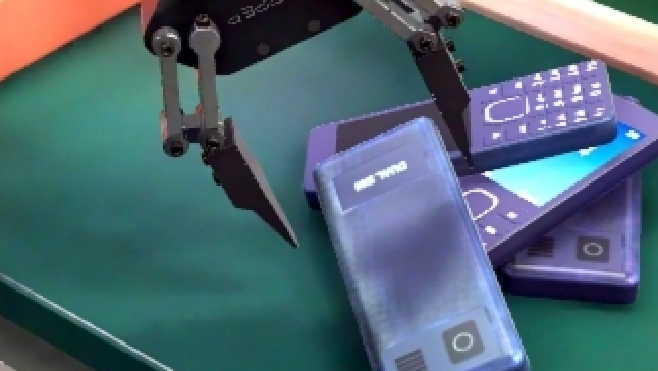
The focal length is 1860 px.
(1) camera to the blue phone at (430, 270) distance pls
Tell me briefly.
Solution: 709mm, roughly.
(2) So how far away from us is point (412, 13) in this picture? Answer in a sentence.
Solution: It's 684mm away.
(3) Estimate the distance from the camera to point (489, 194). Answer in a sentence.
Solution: It's 757mm away.
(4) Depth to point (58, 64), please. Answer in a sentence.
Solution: It's 882mm away.
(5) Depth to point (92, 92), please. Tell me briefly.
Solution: 862mm, roughly.
